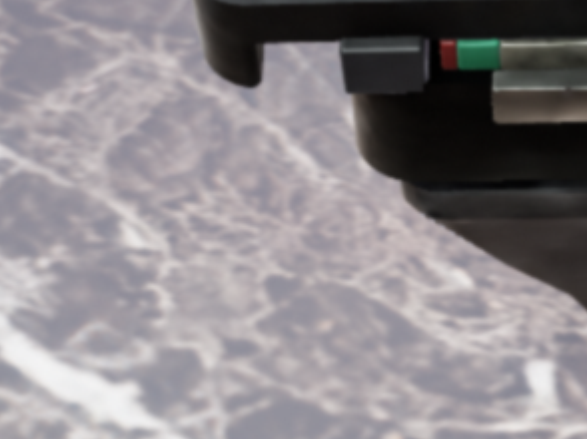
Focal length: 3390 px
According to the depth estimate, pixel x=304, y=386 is 16.9 in from the camera.
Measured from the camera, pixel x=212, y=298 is 17.6 in away.
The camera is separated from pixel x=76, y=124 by 18.9 in.
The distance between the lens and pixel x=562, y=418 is 16.7 in.
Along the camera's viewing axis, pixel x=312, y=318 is 17.4 in out.
